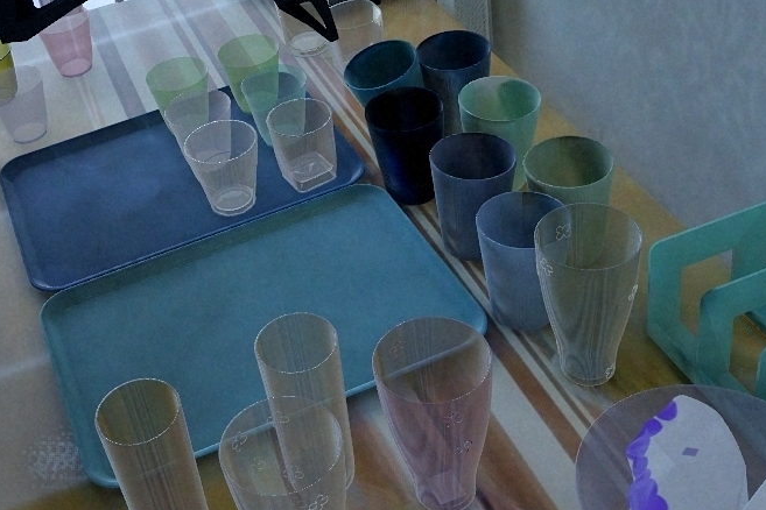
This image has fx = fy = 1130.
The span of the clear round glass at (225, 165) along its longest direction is 0.10 m.
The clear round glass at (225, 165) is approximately 0.07 m in width.
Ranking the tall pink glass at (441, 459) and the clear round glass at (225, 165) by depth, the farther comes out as the clear round glass.
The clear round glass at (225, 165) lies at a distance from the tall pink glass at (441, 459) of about 0.42 m.
